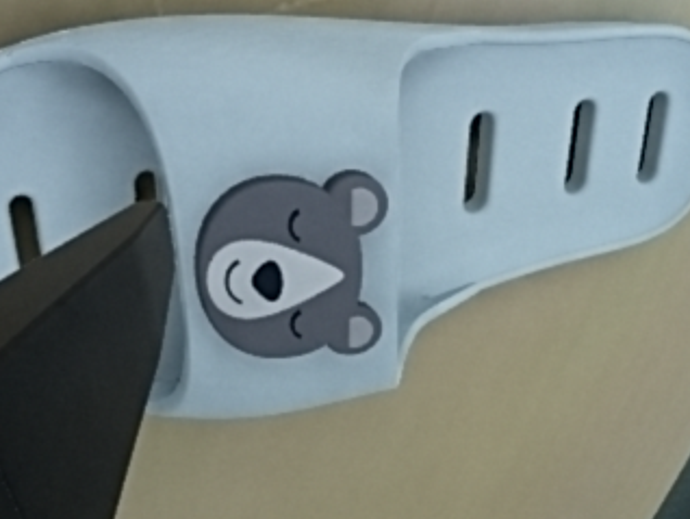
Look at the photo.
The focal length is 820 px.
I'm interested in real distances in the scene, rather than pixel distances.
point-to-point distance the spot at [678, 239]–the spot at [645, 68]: 0.104 metres
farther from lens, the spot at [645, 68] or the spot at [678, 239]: The spot at [678, 239]
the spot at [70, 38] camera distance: 0.162 metres
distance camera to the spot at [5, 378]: 0.067 metres
